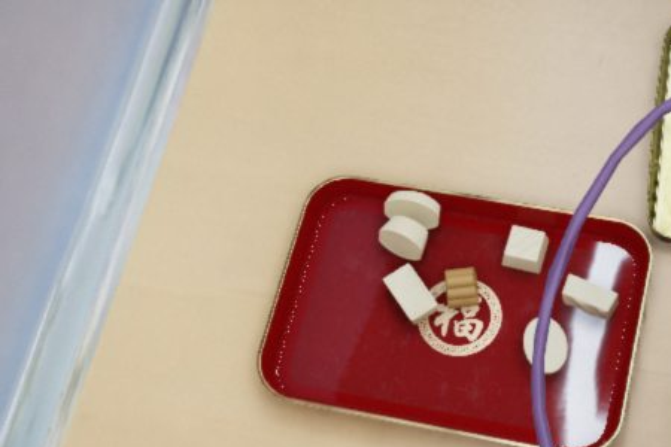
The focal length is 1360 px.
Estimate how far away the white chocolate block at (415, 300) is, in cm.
92.3
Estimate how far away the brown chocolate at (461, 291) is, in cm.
89.5
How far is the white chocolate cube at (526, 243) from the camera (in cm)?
92.9
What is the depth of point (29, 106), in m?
0.871
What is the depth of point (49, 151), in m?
0.909
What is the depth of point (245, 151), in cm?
97.0
